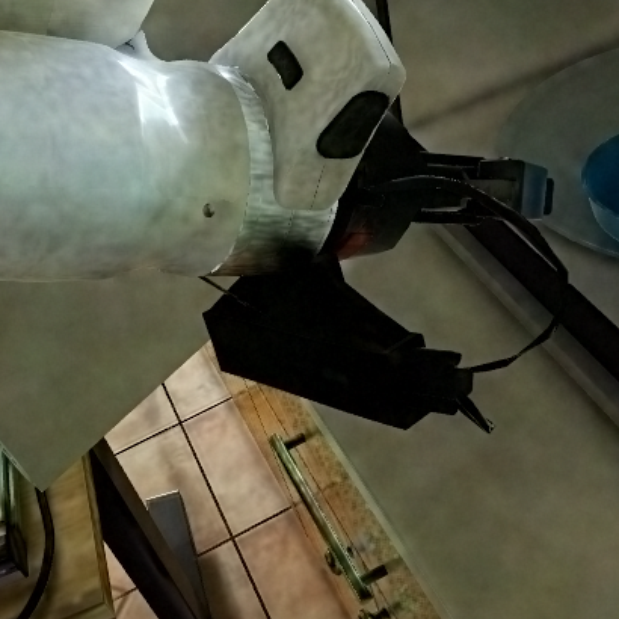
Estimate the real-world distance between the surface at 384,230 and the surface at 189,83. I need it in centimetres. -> 11.6
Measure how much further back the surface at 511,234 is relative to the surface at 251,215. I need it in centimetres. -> 26.9
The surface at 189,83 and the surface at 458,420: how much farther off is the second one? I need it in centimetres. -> 24.2
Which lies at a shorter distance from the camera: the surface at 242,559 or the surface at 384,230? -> surface at 384,230
